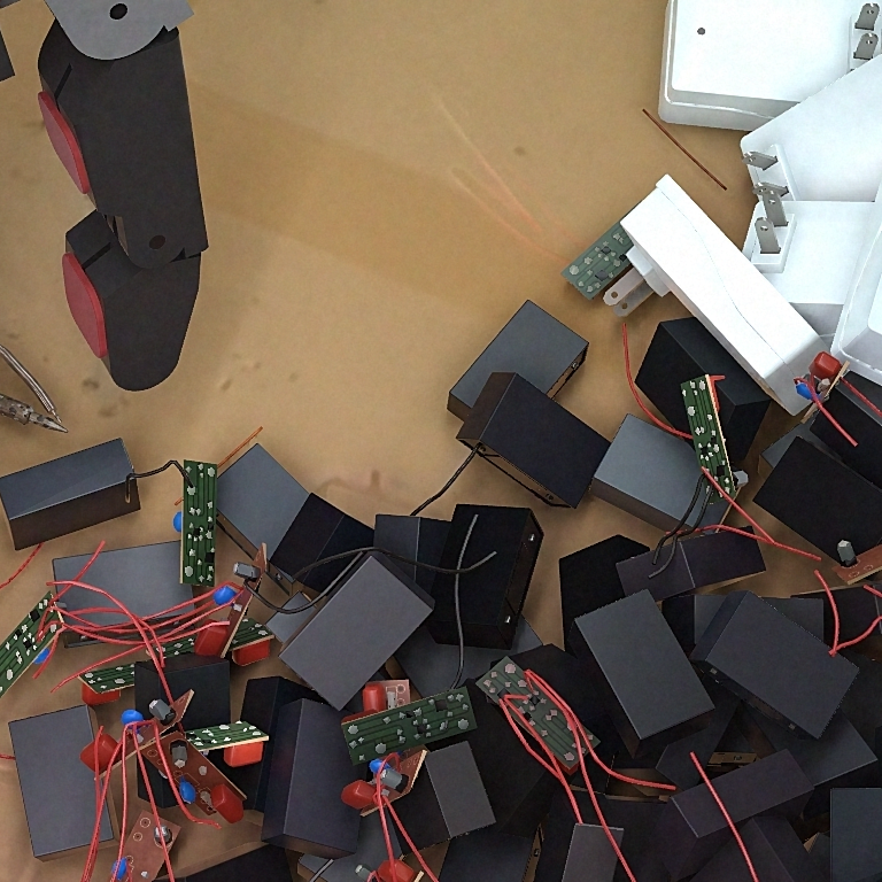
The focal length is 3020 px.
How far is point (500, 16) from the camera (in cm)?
116.5
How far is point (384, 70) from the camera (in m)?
1.156
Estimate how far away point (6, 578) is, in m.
1.080
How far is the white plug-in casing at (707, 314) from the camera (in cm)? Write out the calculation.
Actual span ≈ 9.3 cm
Endpoints: (620, 221), (799, 412)
Span in the image = √((799 − 620)² + (412 − 221)²) = 262 px
Distance from the camera = focal length × actual span ÷ span in the image = 3020 × 9.3 ÷ 262 = 107.2 cm
